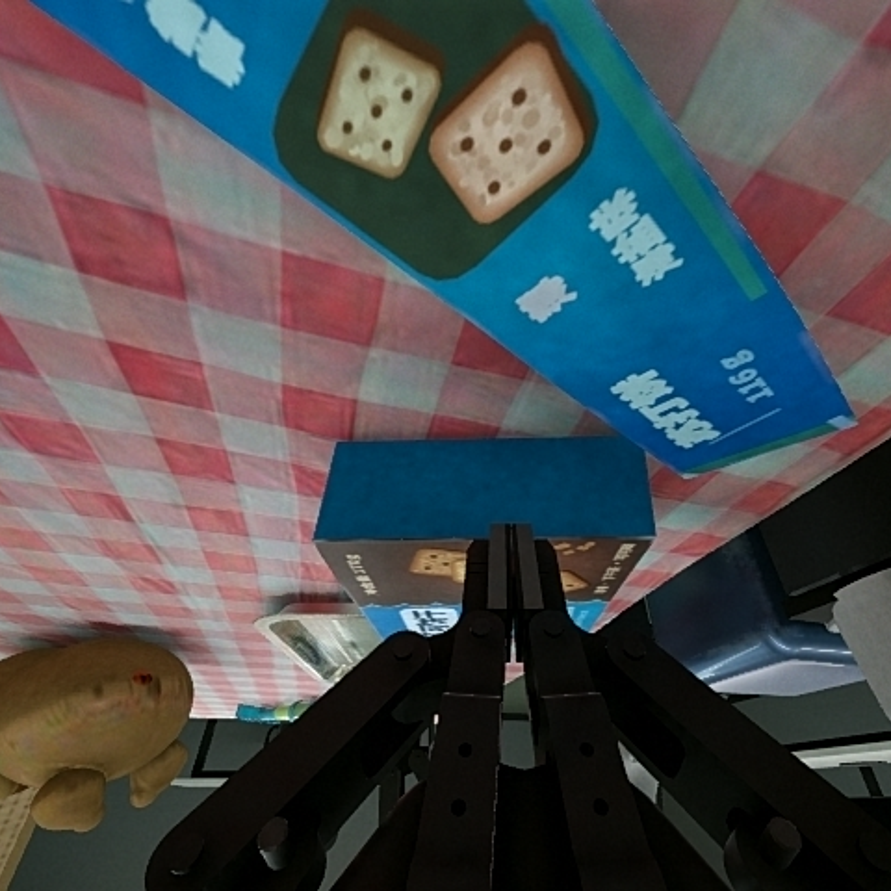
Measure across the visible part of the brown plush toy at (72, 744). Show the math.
Real size ≈ 14.6 cm
Edges: (57, 648), (87, 830)
Size in the image = √((87 − 57)² + (830 − 648)²) = 184 px
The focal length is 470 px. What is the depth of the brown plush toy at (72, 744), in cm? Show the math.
Distance = focal length × real size / size in the image = 470 × 14.6 / 184 = 37.3 cm
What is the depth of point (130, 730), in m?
0.392
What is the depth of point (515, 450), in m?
0.207
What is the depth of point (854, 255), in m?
0.146
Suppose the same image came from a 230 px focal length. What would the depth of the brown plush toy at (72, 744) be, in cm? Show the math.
Distance = focal length × real size / size in the image = 230 × 14.6 / 184 = 18.2 cm
